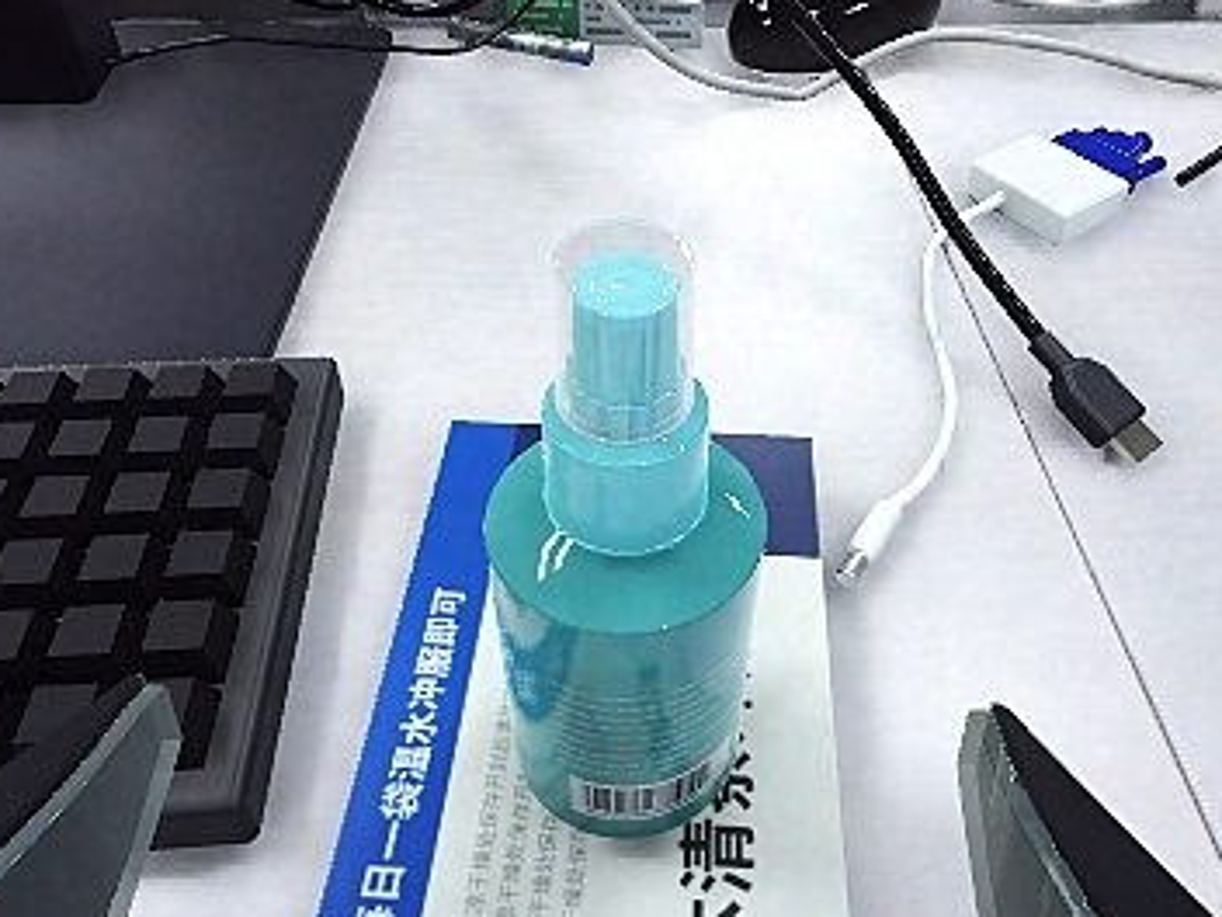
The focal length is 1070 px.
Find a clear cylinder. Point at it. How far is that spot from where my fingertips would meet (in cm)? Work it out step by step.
Where the fingertips would meet: at (570, 730), depth ≈ 10.9 cm
Clear cylinder: at (609, 314), depth ≈ 13.6 cm
Ahead = object depth - fingertip depth = 13.6 - 10.9 = 2.7 cm
Right of the fingertips ≈ 0.2 cm
Down from the fingertips ≈ -4.4 cm
Total distance = sqrt(ahead^2 + right^2 + down^2) = sqrt(2.7^2 + 0.2^2 + (-4.4)^2) = 5.2 cm
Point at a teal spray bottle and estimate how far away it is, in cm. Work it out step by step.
Pixel: (630, 745)
Opposite edges: (499, 640), (753, 640)
Span in pixels = 753 - 499 = 254 px
Physical span ≈ 4.3 cm
Depth = focal length * physical span / span in pixels = 1070 * 4.3 / 254 = 18.1 cm
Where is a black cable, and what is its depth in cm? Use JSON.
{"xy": [1126, 432], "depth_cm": 31.6}
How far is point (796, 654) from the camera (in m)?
0.240
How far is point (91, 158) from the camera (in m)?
0.410
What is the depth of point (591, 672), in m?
0.168
